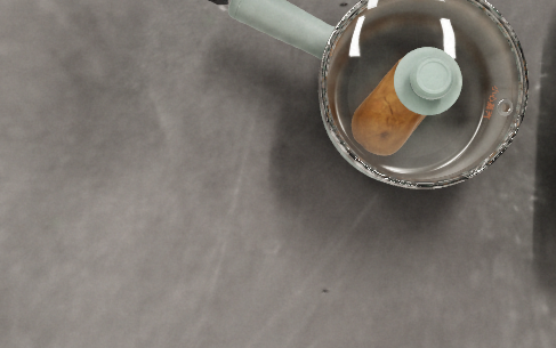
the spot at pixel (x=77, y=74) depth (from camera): 29.1 in
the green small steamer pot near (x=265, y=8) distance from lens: 26.1 in
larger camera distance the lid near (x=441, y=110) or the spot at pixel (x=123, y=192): the spot at pixel (x=123, y=192)
